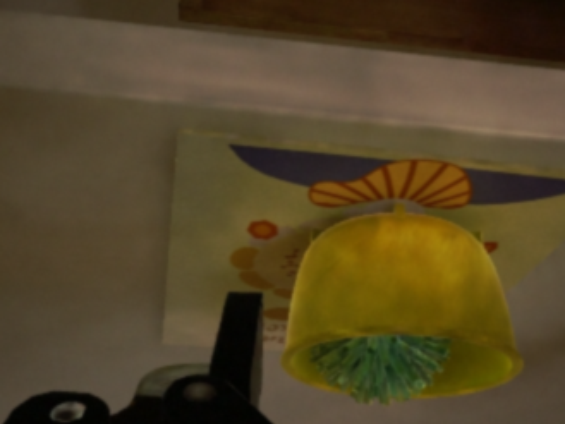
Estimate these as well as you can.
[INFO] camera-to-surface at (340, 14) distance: 38.2 cm.
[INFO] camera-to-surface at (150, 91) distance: 16.3 cm.
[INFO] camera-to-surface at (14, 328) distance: 29.4 cm.
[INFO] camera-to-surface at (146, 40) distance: 16.9 cm.
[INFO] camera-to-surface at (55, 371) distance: 34.3 cm.
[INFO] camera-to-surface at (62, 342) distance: 30.7 cm.
